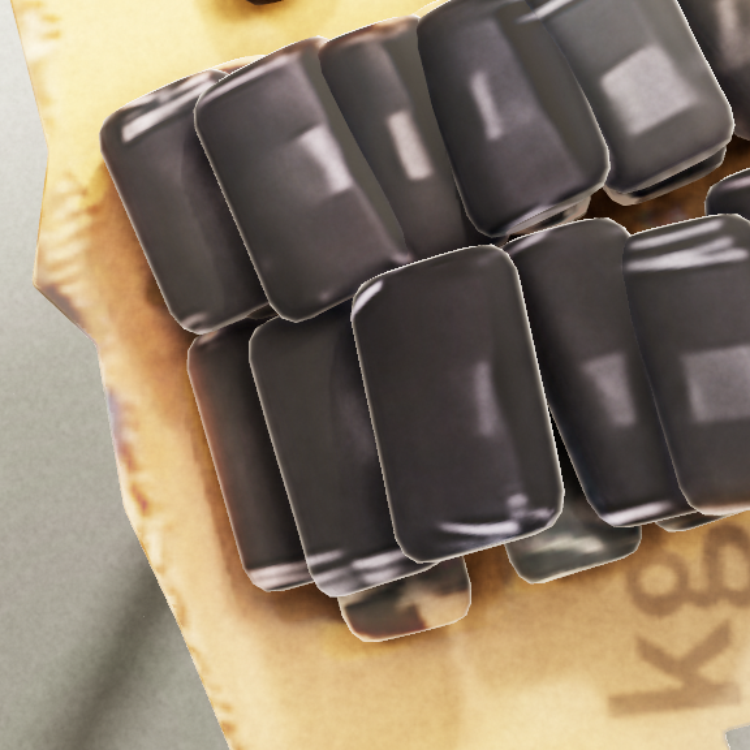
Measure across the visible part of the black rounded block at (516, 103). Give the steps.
Real span ≈ 3.9 cm
Opposite edges: (440, 131), (577, 82)
Apparent span = √((577 - 440)² + (131 - 82)²) = 145 px
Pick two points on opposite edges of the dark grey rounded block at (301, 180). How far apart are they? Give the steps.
Real span ≈ 4.0 cm
Opposite edges: (230, 211), (363, 154)
Apparent span = √((363 - 230)² + (211 - 154)²) = 145 px
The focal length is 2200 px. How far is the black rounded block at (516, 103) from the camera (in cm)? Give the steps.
Distance from the camera = focal length · real span / apparent span = 2200 · 3.9 / 145 = 59.2 cm
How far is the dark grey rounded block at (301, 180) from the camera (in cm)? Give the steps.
Distance from the camera = focal length · real span / apparent span = 2200 · 4.0 / 145 = 60.7 cm
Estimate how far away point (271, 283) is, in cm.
60.7
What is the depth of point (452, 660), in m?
0.627
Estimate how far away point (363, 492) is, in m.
0.600
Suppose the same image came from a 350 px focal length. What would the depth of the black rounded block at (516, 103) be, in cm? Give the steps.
Distance from the camera = focal length · real span / apparent span = 350 · 3.9 / 145 = 9.4 cm
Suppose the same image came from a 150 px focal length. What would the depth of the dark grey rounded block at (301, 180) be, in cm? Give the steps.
Distance from the camera = focal length · real span / apparent span = 150 · 4.0 / 145 = 4.1 cm
